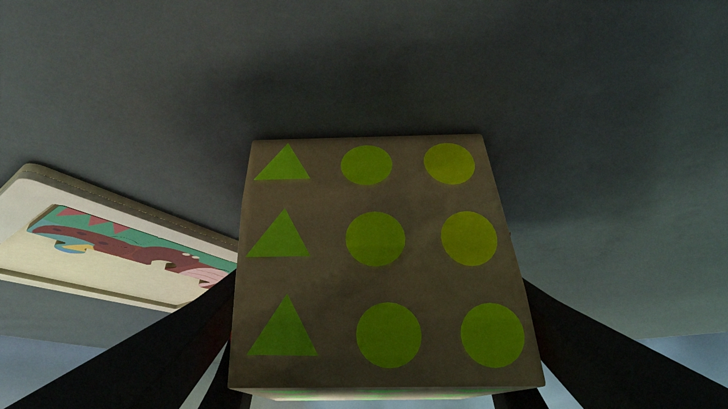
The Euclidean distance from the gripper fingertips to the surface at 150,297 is 14.9 cm.
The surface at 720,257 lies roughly 16.5 cm from the fingertips.
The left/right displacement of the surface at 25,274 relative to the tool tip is 15.3 cm left.
